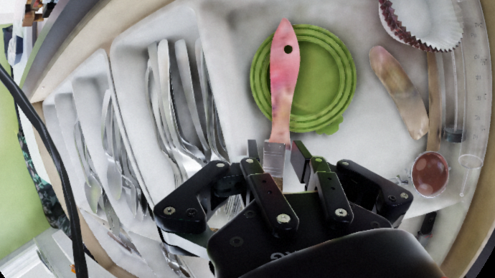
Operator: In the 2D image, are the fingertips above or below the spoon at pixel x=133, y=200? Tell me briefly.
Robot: In the 2D image, the fingertips are above the spoon at pixel x=133, y=200.
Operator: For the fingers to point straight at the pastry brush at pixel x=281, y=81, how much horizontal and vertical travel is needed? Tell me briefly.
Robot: Shift 0.6 cm right and 5.9 cm up.
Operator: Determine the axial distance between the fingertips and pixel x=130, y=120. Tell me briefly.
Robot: 3.2 cm.
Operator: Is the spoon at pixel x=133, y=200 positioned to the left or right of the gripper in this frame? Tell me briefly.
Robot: Left!
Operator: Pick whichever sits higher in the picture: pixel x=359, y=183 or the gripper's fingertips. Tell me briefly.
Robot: The gripper's fingertips are higher in the picture.
